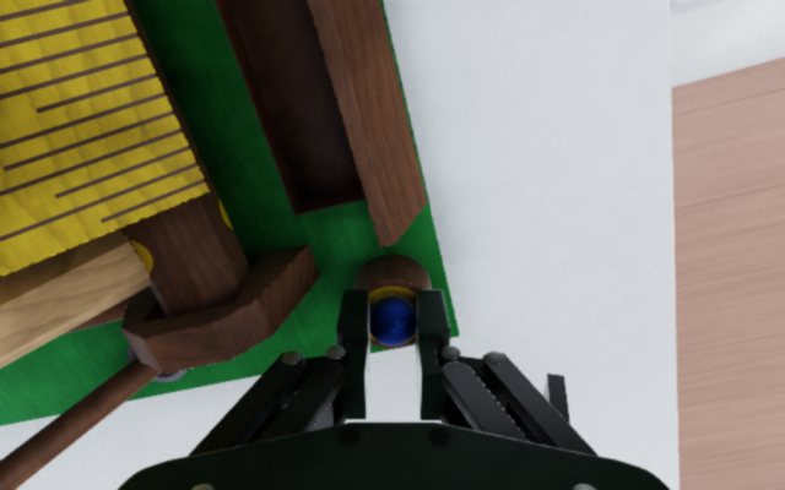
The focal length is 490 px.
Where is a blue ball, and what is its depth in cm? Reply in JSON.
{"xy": [400, 312], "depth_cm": 13.2}
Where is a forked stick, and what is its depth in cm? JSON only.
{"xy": [134, 377], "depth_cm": 15.7}
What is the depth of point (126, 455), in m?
0.210
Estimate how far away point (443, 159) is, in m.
0.149
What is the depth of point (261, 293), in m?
0.126
